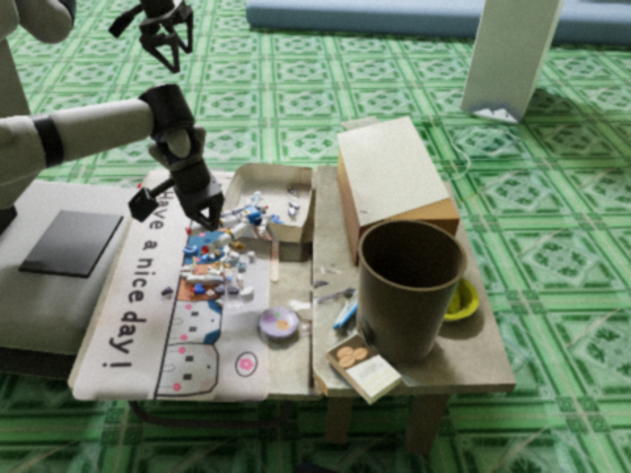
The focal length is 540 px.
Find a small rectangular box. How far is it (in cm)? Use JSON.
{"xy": [366, 375], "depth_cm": 78.4}
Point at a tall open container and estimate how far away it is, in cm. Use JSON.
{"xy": [425, 275], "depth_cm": 84.3}
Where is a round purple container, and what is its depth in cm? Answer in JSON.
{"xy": [280, 329], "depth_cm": 89.7}
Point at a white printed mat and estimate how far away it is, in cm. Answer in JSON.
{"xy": [129, 361], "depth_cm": 86.2}
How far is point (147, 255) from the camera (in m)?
1.053
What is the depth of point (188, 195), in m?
0.848
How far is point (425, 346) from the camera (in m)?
0.797
